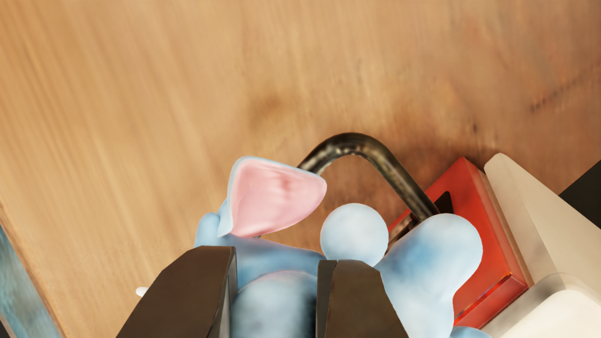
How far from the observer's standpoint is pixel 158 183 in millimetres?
314

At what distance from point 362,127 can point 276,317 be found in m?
0.176

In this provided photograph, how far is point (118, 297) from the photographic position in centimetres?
34.5

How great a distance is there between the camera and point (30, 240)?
1.080 ft

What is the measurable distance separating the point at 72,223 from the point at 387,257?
19.5 cm

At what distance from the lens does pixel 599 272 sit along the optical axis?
0.263 metres

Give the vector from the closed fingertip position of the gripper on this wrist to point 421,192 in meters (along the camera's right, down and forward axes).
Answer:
(0.050, -0.018, 0.121)

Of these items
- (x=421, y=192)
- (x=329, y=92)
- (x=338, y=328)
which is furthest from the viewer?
(x=329, y=92)

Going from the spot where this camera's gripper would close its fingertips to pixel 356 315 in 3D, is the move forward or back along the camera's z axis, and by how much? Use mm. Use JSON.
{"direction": "back", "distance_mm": 27}

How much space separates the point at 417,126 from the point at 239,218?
14.6 cm

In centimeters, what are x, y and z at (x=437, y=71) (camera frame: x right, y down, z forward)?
(5.5, -3.9, 28.8)

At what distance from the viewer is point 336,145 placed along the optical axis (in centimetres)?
26.3

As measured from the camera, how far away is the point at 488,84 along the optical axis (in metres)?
0.291

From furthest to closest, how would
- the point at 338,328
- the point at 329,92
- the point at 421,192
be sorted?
the point at 329,92
the point at 421,192
the point at 338,328

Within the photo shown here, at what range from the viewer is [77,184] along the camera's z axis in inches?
12.39

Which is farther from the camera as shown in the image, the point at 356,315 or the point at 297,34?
the point at 297,34

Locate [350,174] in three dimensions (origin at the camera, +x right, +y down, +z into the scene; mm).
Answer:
(22, 2, 312)

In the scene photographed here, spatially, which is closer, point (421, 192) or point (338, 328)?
point (338, 328)

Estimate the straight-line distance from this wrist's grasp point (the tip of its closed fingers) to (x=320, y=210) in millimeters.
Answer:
171

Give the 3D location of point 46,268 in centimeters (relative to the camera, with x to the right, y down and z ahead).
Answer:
(-11.8, 4.6, 33.7)

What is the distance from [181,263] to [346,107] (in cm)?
17.2

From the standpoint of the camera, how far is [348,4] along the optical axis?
27.5 cm

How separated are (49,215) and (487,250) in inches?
7.52

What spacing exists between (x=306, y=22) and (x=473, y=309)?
123 mm

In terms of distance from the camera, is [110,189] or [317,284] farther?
[110,189]

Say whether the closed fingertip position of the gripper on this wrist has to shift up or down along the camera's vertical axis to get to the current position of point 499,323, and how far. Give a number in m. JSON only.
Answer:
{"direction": "down", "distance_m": 0.022}

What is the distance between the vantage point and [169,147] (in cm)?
30.6
